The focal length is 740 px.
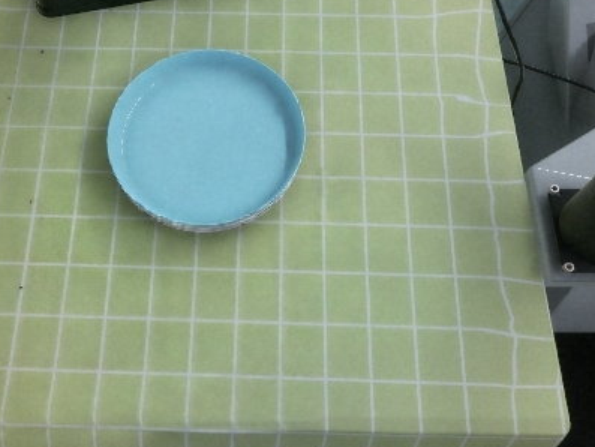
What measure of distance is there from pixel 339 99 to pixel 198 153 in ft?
0.520

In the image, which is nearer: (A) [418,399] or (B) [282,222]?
(A) [418,399]

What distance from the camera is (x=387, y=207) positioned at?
0.711 m

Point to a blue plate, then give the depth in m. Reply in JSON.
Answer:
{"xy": [240, 137], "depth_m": 0.699}

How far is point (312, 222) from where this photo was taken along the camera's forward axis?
2.301ft

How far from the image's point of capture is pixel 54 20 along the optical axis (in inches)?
29.81

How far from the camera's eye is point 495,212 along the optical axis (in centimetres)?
71.8

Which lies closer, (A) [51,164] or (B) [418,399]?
(B) [418,399]

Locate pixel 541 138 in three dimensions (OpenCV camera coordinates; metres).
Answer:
(0.351, -0.124, 1.099)

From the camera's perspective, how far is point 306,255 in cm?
69.0

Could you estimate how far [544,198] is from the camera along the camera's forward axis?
715 millimetres

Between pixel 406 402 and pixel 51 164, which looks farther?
pixel 51 164

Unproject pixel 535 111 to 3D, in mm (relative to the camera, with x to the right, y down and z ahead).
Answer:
(349, -166, 1118)

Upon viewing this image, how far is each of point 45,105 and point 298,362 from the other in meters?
0.355

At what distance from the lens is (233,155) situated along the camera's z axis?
69.2 cm

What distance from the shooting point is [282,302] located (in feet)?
2.208

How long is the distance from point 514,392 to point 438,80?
0.309 meters

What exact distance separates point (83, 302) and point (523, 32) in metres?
0.819
